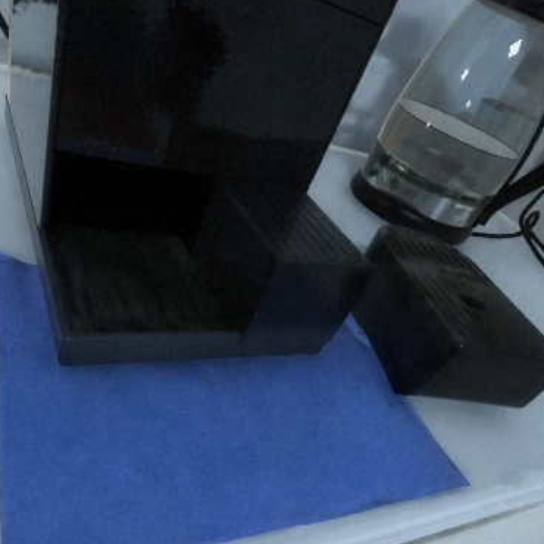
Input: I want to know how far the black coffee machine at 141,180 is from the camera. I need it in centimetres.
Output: 34.7cm.
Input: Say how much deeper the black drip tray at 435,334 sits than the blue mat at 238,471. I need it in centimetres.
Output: 8.5cm.
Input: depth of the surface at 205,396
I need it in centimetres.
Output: 24.5cm.
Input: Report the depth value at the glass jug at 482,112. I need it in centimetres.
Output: 55.0cm.
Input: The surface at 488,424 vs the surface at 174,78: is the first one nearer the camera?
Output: No.
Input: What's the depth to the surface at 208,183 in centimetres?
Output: 31.3cm.
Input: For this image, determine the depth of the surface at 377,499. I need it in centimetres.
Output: 23.2cm.
